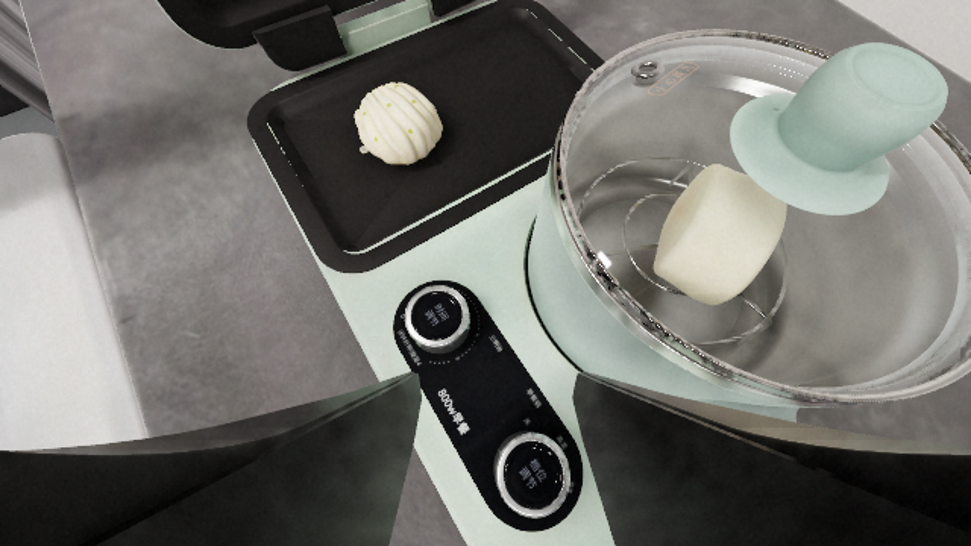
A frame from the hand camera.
Would the cream twisted bun make it through a 100 mm-wide passage?
A. Yes B. No
A.

Give an estimate of the distance between the cream twisted bun seen at <398, 116> and the clear pot lid seen at <773, 269>.
A. 416 mm B. 101 mm C. 205 mm D. 50 mm
C.

Compute the depth of the clear pot lid in camera coordinates.
A. 103 mm B. 32 mm C. 18 mm D. 58 mm
A.

